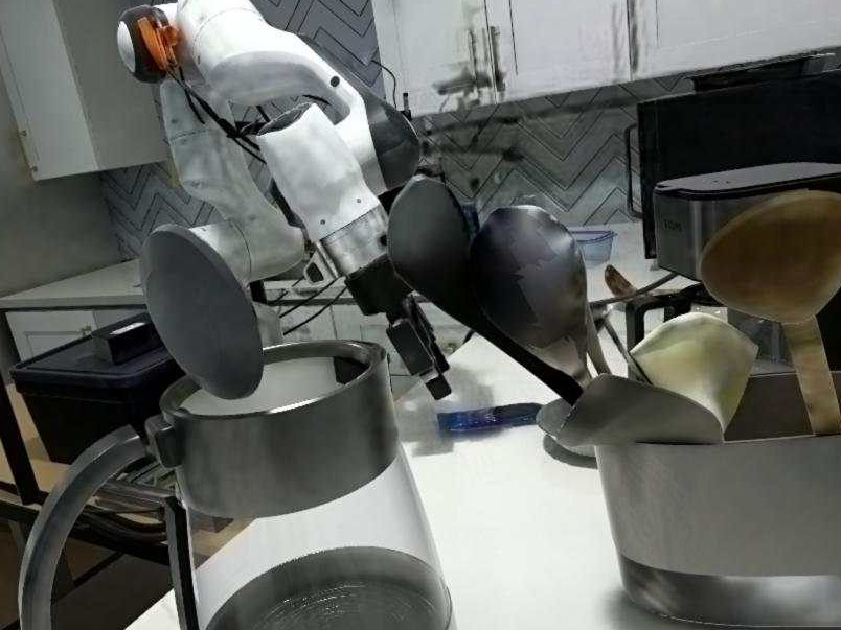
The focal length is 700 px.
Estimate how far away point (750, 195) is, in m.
0.593
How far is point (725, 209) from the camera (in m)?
0.599
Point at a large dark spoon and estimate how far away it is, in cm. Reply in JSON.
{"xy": [517, 282], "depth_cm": 39.3}
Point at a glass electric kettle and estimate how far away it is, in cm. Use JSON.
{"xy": [312, 496], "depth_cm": 33.8}
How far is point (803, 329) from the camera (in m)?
0.365
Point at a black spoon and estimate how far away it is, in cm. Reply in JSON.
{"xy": [424, 216], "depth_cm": 36.8}
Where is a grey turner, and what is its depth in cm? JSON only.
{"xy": [614, 405], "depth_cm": 39.6}
